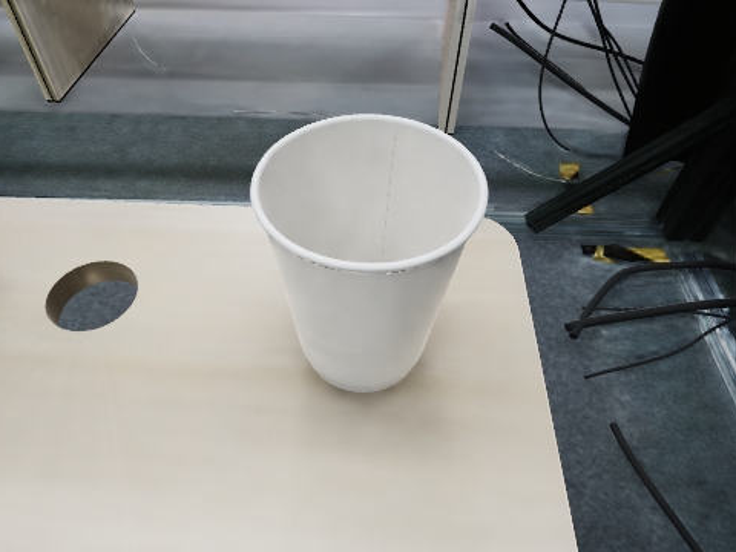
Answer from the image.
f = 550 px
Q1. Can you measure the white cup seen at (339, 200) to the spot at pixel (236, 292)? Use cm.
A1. 9.2 cm

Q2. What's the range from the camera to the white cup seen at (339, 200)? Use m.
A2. 0.262 m

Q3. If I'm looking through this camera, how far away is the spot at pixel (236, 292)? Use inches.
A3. 12.3 in

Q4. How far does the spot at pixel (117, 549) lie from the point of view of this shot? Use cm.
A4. 22.3 cm

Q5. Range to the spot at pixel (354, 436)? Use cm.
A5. 26.0 cm

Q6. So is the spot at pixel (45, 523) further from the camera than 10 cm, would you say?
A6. yes

